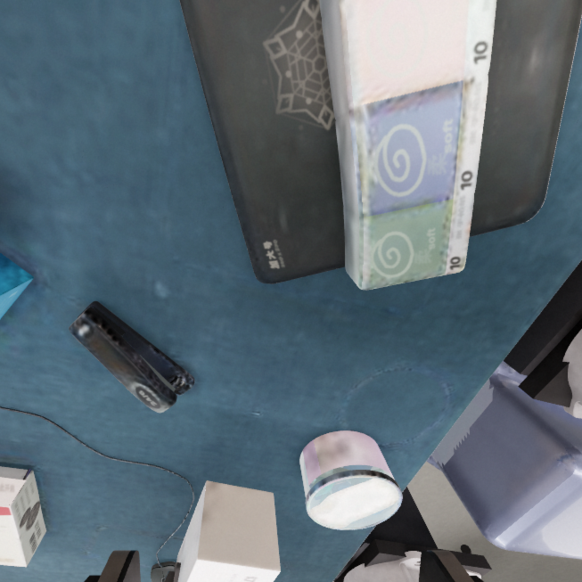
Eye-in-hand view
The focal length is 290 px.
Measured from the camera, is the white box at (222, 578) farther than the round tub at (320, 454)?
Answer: no
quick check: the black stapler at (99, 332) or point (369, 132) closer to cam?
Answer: point (369, 132)
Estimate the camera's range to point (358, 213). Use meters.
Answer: 0.204
